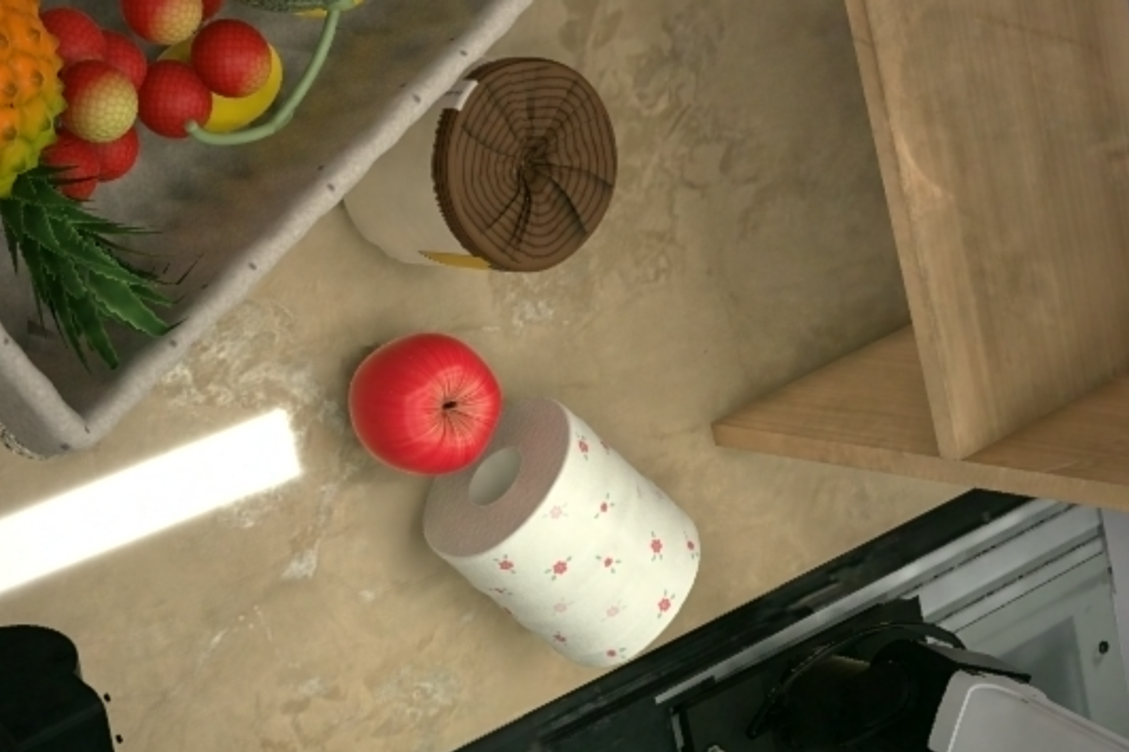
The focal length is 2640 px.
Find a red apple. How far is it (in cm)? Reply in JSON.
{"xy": [425, 415], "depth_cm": 141.0}
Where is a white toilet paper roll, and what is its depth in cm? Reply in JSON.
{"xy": [603, 540], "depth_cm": 144.7}
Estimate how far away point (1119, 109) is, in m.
1.50
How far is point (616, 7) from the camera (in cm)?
154.5
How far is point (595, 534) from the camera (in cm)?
144.3
